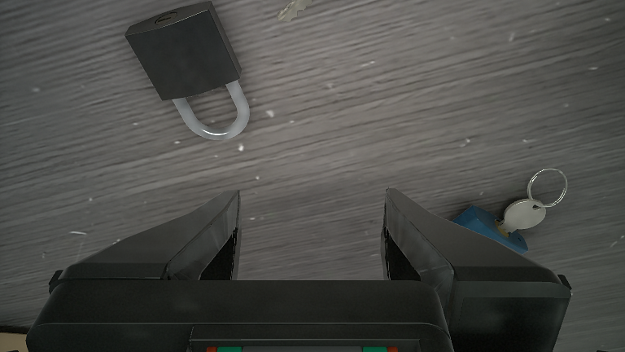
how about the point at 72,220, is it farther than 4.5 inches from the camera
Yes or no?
Yes.
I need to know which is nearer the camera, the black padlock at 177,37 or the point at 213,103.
The black padlock at 177,37.
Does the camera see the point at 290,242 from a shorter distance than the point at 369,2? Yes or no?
No.
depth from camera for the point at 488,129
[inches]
9.0 inches.
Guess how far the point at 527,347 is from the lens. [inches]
4.2 inches.
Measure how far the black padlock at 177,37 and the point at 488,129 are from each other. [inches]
5.1 inches.
